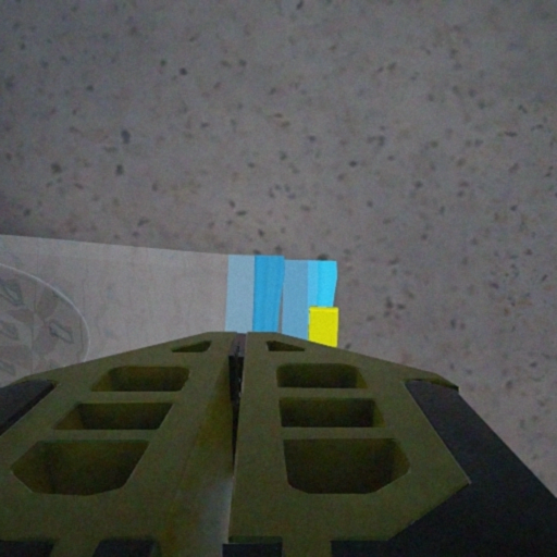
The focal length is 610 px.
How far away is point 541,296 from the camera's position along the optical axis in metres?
0.206

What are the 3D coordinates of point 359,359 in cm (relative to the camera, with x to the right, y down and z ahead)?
(1.1, 1.1, 8.2)

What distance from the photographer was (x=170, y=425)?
61mm

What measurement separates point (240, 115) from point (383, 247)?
0.066m

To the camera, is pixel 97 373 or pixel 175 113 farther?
pixel 175 113

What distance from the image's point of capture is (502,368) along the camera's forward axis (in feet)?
0.679

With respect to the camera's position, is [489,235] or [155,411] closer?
[155,411]

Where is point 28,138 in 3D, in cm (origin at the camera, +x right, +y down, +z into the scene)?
(-8.7, -4.9, 21.1)

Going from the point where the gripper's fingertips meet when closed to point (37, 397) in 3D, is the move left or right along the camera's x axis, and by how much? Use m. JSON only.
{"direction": "left", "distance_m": 0.021}

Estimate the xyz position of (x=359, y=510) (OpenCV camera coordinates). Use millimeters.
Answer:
(6, 17, 44)

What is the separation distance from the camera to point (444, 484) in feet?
0.158

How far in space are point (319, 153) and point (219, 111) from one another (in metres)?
0.037

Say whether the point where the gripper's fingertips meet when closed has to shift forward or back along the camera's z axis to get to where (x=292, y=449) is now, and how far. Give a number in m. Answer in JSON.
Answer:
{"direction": "back", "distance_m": 0.047}

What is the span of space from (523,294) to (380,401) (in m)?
0.158

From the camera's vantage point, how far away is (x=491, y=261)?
206mm

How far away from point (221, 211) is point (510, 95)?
4.14 inches

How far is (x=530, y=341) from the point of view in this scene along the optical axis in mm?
206

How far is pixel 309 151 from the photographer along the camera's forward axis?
0.207 metres

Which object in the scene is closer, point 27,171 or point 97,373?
point 97,373

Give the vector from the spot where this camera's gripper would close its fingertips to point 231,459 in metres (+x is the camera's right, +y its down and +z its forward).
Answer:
(-0.001, 0.013, -0.013)

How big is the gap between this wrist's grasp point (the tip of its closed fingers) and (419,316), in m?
0.116

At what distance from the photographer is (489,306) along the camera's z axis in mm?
206

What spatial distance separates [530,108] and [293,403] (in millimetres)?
175

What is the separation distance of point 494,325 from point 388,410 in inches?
6.14

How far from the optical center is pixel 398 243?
207 millimetres
